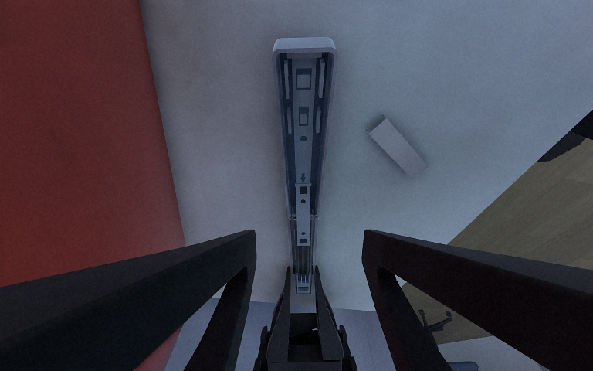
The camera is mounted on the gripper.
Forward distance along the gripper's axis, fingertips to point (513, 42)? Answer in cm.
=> Still 4.6 cm.
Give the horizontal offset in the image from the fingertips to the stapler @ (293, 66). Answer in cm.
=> 0.6 cm to the left, more or less.
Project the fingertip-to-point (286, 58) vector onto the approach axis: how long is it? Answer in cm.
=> That'd be 1.6 cm.
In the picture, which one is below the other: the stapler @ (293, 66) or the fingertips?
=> In the picture, the fingertips are below the stapler @ (293, 66).
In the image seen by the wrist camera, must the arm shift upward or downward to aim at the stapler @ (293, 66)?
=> Head up to aim at the stapler @ (293, 66).
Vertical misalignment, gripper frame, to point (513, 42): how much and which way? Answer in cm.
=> 8.5 cm up.
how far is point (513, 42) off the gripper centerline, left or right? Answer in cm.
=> 10.3 cm to the right, roughly.
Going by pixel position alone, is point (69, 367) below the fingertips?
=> Yes.
